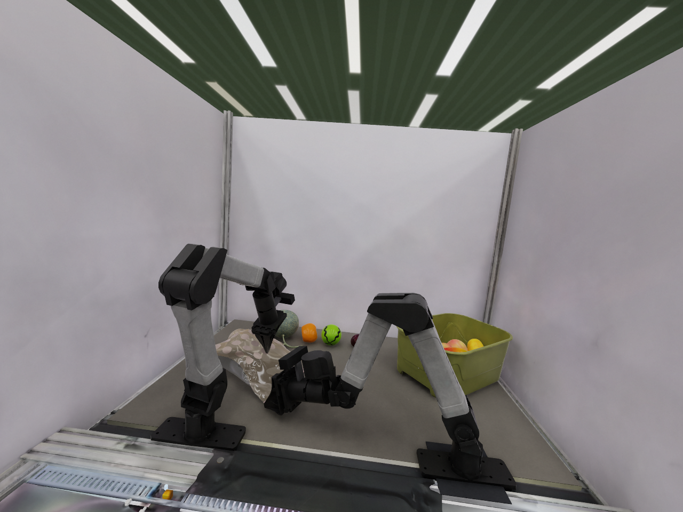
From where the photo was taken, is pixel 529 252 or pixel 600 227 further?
pixel 529 252

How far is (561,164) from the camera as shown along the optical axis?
918 millimetres

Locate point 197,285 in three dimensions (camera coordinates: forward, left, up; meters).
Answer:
(0.568, 0.279, -0.056)

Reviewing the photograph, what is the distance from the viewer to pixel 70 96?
0.623m

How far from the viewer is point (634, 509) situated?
0.593 metres

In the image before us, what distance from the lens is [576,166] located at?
0.851 m

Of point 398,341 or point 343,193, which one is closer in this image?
point 398,341

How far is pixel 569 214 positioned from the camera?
86.1 cm

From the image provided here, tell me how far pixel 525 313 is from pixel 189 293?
106.1 cm

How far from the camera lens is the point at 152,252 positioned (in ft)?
2.989

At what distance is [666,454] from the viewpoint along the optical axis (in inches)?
21.42

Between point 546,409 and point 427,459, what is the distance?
1.555 feet

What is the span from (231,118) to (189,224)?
52.5 cm

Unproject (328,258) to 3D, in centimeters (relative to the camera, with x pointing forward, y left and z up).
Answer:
(133.6, 6.0, -1.1)

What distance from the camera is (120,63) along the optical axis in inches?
28.97

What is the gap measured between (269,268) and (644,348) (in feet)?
4.047

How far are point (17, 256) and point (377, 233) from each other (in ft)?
3.548

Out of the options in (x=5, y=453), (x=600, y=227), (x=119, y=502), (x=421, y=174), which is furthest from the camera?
(x=421, y=174)

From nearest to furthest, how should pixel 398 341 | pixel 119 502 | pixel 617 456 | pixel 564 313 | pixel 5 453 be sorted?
pixel 119 502
pixel 5 453
pixel 617 456
pixel 564 313
pixel 398 341

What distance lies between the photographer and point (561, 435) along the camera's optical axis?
0.811 m

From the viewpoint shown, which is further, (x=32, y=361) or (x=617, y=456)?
(x=617, y=456)

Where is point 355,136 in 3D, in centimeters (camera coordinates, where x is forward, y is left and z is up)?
(125.6, -5.8, 51.1)

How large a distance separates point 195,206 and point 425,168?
0.944 meters
